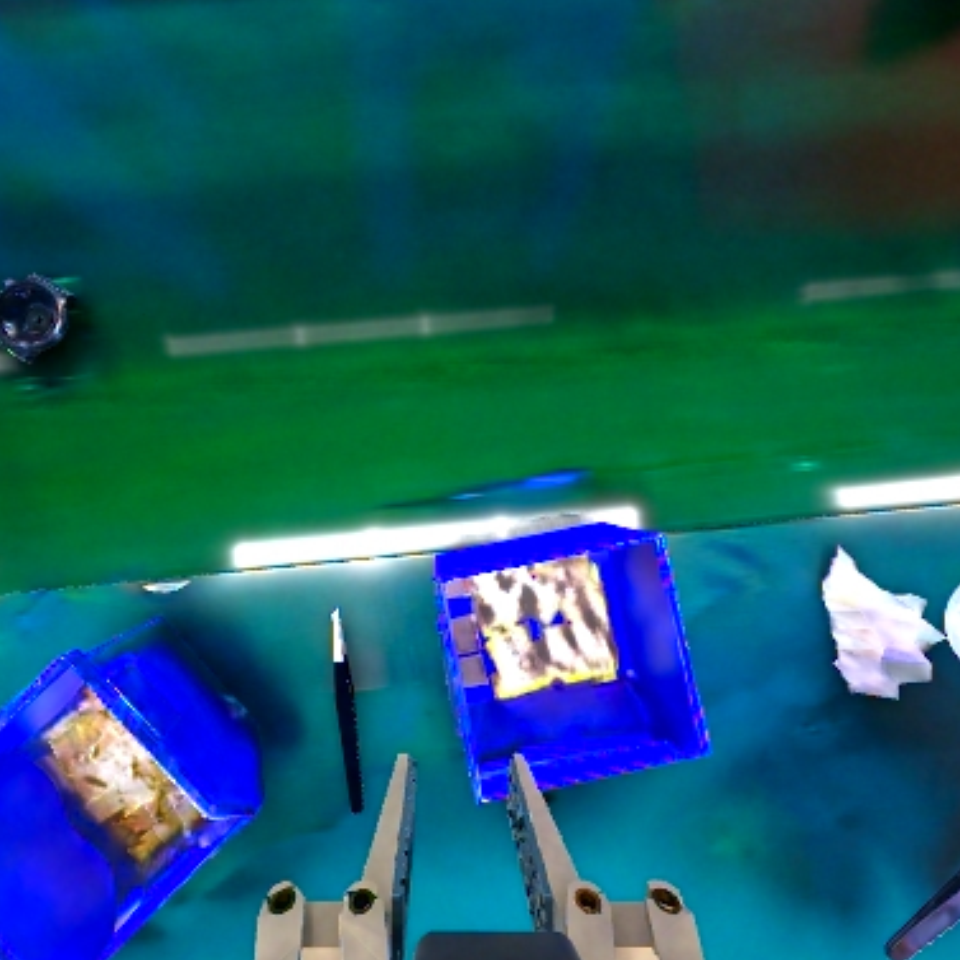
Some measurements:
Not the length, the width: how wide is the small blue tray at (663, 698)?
4.5 in

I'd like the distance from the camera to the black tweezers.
9.0 in

